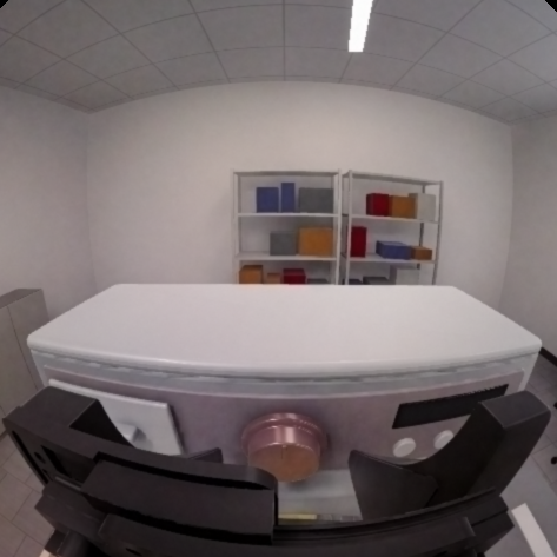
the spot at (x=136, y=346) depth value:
137 millimeters
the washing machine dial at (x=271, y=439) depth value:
119 millimeters
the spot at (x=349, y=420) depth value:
134 millimeters
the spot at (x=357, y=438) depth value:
138 millimeters
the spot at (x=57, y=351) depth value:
129 millimeters
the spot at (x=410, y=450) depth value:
137 millimeters
